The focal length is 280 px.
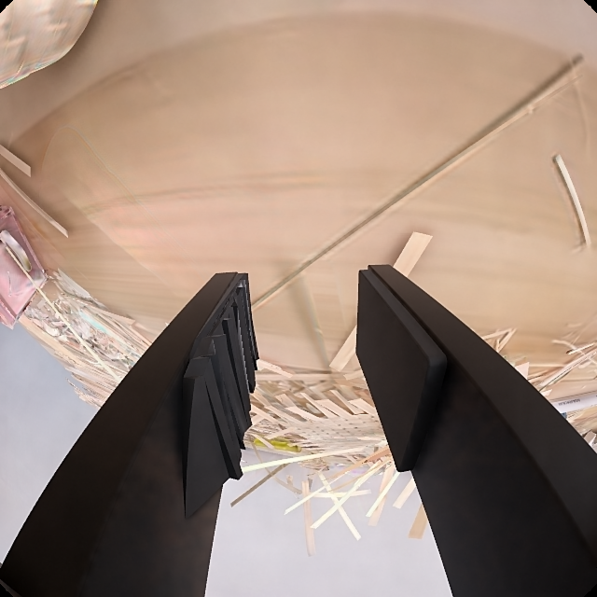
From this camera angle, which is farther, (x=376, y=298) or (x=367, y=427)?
(x=367, y=427)

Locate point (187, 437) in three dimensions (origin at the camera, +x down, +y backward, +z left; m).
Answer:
(0.018, -0.031, 0.014)

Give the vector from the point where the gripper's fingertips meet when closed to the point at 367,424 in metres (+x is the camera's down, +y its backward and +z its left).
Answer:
(0.121, -0.178, -0.067)

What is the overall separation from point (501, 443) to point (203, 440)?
0.04m

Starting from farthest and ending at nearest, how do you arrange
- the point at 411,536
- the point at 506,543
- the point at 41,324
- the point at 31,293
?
the point at 41,324
the point at 31,293
the point at 411,536
the point at 506,543

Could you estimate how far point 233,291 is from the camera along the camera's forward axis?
0.06 metres

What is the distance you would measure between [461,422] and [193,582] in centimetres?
4.2

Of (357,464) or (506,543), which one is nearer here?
(506,543)

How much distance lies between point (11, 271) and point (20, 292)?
0.076 feet

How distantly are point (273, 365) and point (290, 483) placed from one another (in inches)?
9.58

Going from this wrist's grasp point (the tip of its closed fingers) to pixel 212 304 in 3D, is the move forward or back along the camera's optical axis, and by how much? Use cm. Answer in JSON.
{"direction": "back", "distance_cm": 2.7}

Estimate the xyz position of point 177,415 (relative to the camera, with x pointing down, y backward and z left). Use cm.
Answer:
(1.5, -3.2, 1.5)

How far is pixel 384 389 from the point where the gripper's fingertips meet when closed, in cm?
3.4

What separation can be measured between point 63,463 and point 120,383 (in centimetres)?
1.4

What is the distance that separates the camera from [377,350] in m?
0.06

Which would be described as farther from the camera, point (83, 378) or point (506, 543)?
point (83, 378)

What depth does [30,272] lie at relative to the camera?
0.588 feet

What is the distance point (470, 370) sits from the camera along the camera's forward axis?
0.03 meters

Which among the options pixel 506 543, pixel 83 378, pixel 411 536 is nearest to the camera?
pixel 506 543

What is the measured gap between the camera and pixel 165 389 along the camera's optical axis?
0.100 ft

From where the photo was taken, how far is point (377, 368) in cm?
6.2

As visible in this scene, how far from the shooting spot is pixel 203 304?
0.182 feet

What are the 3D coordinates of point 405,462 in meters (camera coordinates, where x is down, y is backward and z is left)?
(0.030, -0.043, -0.019)

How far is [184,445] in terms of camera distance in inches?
1.22

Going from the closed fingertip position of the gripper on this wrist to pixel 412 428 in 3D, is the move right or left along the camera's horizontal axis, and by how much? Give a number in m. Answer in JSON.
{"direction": "right", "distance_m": 0.016}

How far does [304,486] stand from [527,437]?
1.234ft

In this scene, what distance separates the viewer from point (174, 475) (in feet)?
0.09
